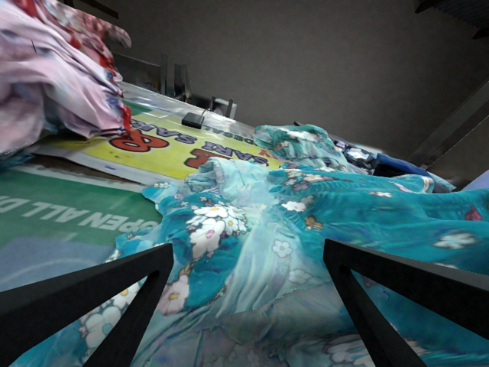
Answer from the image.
**Question:** According to the camera on the gripper, do we move up or down to point at the spot at pixel (29,40)?
**Answer:** up

**Question:** left or right of the jaws: the spot at pixel (29,40)
**Answer:** left

**Question:** If we only count the gripper's forward direction, how far is the spot at pixel (29,40) from the fingertips? In centimeters, please.
**Answer:** 12

**Question:** What move in the plane normal to the approach direction makes the tool tip face the spot at pixel (185,274) head-on? In centimeters, please. Use signs: + is right and down.
**Answer:** -4, +3

